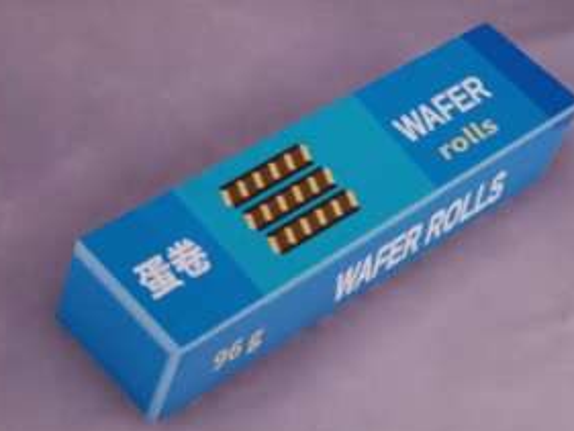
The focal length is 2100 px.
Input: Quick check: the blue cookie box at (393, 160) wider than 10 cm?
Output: No.
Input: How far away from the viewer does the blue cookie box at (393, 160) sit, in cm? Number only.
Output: 74.3
